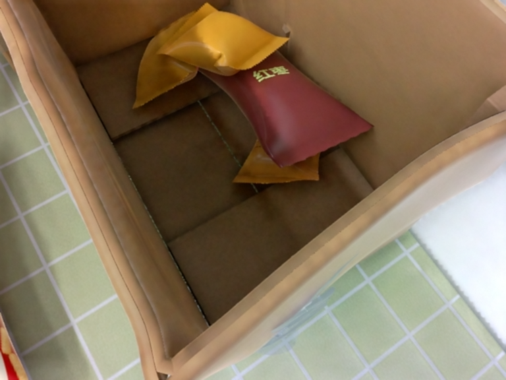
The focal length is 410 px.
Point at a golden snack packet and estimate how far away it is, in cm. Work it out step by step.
Position in the image: (195, 43)
Edge pixels: (211, 71), (235, 14)
Span in pixels = √((235 − 211)² + (71 − 14)²) = 62 px
Actual span ≈ 4.8 cm
Depth = focal length × actual span / span in pixels = 410 × 4.8 / 62 = 31.7 cm
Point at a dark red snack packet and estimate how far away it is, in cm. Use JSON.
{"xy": [323, 120], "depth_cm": 28.8}
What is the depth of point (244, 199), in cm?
32.6
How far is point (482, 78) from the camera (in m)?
0.190
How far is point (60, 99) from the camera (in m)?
0.166
